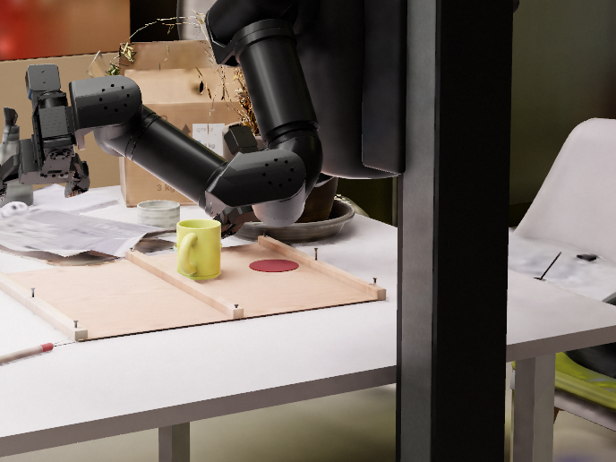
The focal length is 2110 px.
Question: How far is the beige wooden board at pixel (96, 298) from where the picture was taken?
Answer: 11.9 feet.

Question: How far back from the lens is the white chair at pixel (578, 205)?
Answer: Depth: 16.1 feet.

Question: The beige wooden board at pixel (96, 298) and pixel (604, 423): distance?
Answer: I get 3.4 feet.

Question: So how far away from us is the yellow green mug at pixel (192, 247) in this picture?
Answer: About 12.3 feet.

Question: Say the depth of pixel (432, 435).
Answer: 10.4 feet from the camera.

Question: Taking pixel (428, 55) as the closer one, how much farther is pixel (188, 71)?
Answer: Pixel (188, 71) is 4.3 feet farther back.

